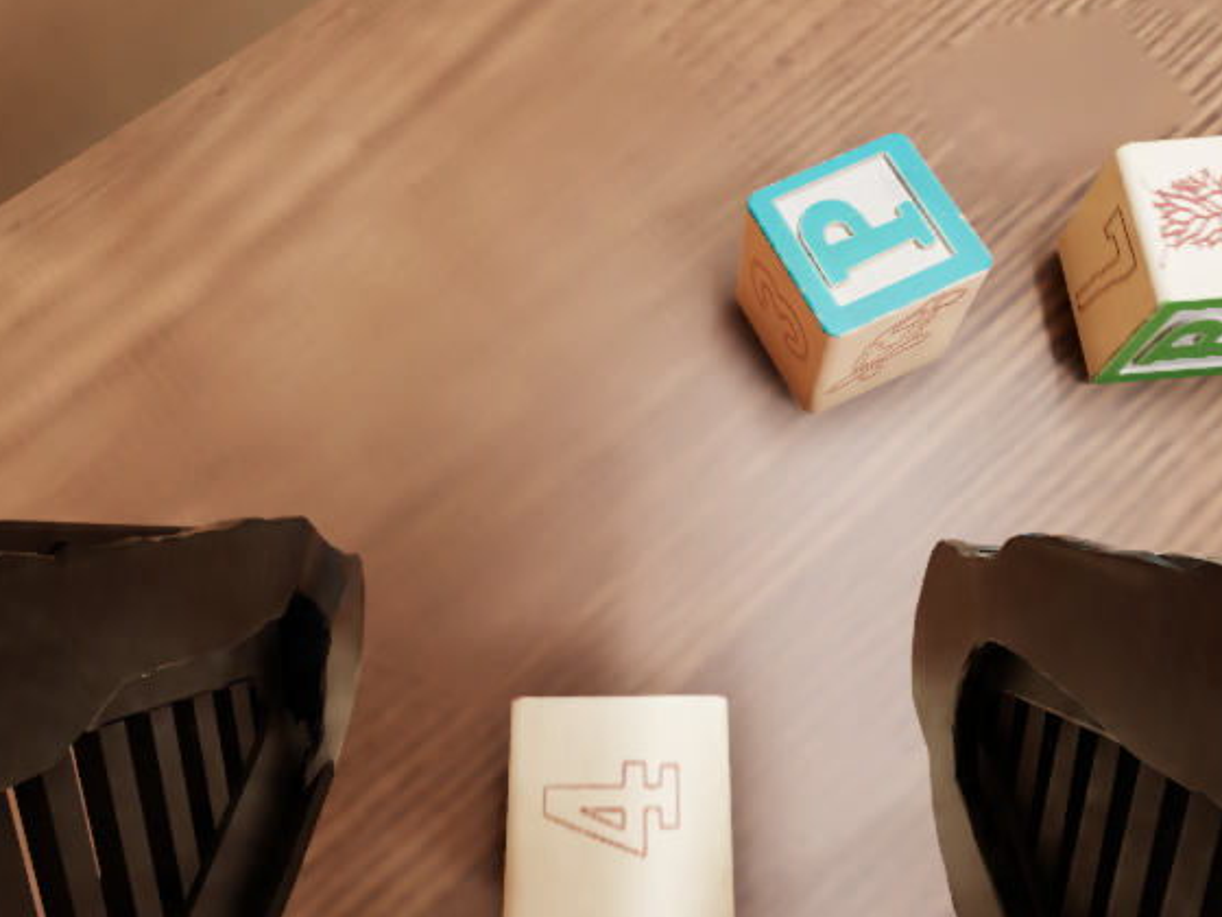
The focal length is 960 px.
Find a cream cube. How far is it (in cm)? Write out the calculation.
Location: (574, 865)
Opposite edges: (508, 814), (730, 814)
Size in the image = 730 - 508 = 222 px
Physical size ~ 2.9 cm
Depth = focal length * physical size / size in the image = 960 * 2.9 / 222 = 12.5 cm
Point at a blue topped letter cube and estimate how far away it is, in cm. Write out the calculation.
Location: (897, 276)
Opposite edges: (748, 320), (966, 218)
Size in the image = sqrt((966 - 748)**2 + (320 - 218)**2) = 241 px
Physical size ~ 4.2 cm
Depth = focal length * physical size / size in the image = 960 * 4.2 / 241 = 16.7 cm
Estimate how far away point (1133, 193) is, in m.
0.157
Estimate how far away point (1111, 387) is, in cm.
17.8
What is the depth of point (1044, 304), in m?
0.184
